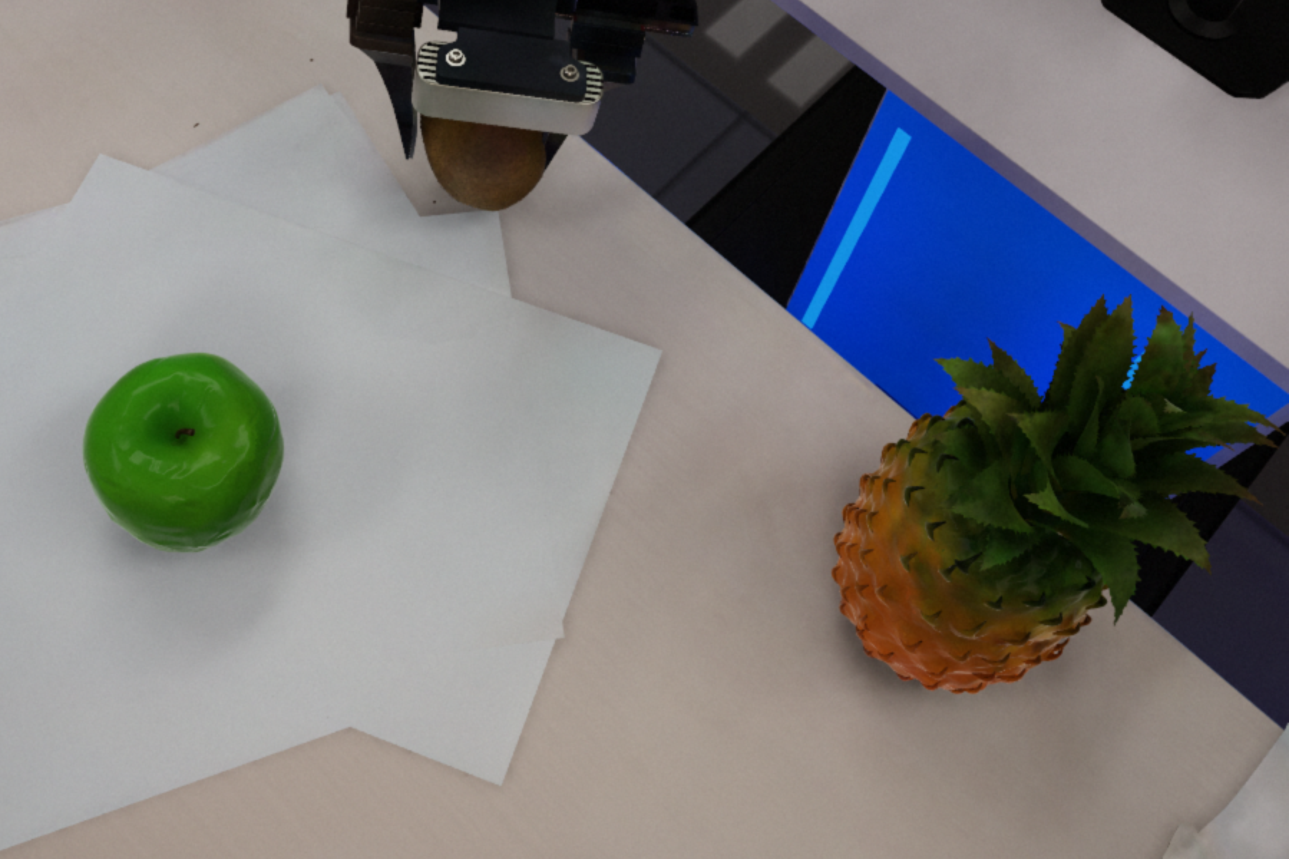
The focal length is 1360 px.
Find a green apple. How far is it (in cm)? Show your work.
Pixel: (208, 453)
Opposite edges: (114, 521), (255, 381)
Apparent size = √((255 - 114)² + (521 - 381)²) = 199 px
Physical size ≈ 7.8 cm
Distance from the camera = focal length × physical size / apparent size = 1360 × 7.8 / 199 = 53.3 cm
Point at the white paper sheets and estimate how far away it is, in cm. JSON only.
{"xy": [595, 366], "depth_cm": 64.2}
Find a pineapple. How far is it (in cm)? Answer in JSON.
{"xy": [985, 547], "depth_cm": 47.3}
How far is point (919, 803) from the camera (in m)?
0.561
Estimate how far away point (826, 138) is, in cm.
142.4
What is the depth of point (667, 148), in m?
1.580
